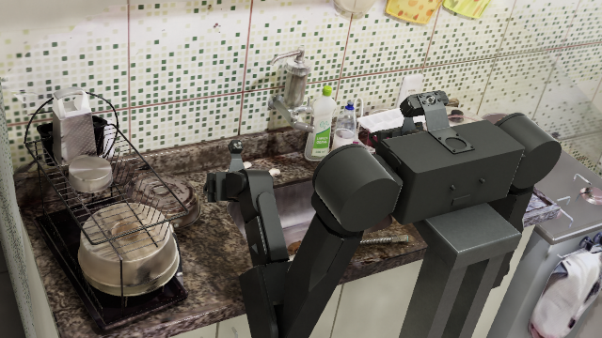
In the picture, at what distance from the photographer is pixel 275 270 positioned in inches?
53.38

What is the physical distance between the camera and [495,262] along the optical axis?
127.2cm

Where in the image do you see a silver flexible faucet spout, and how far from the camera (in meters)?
(390, 238), 1.737 meters

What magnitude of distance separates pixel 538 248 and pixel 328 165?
46.98 inches

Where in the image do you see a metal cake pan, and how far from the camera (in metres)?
(137, 290), 1.426 metres

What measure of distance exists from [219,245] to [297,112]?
42.4cm

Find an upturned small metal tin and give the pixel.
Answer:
(96,174)

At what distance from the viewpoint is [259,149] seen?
1.960 m

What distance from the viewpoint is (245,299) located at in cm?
137.7

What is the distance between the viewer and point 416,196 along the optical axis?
1.182 metres

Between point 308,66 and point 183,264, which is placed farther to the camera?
point 308,66

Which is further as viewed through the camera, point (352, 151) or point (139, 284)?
point (139, 284)

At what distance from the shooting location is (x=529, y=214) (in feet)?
6.310

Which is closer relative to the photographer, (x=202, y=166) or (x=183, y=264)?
(x=183, y=264)

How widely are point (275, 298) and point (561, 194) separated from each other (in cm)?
132.5

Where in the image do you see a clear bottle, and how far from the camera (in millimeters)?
(344, 135), 1914 millimeters

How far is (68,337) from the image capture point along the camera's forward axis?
1.374 meters

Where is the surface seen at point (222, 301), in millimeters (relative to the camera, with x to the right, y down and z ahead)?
(-174, 296, 1498)

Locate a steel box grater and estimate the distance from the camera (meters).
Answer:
(66, 128), 1.450 meters

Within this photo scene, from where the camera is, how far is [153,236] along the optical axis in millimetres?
1376

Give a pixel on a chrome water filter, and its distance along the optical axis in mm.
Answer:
[290, 98], 1824 mm

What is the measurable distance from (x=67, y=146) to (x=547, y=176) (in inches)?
64.13

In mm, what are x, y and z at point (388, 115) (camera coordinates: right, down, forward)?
(263, -163, 2035)
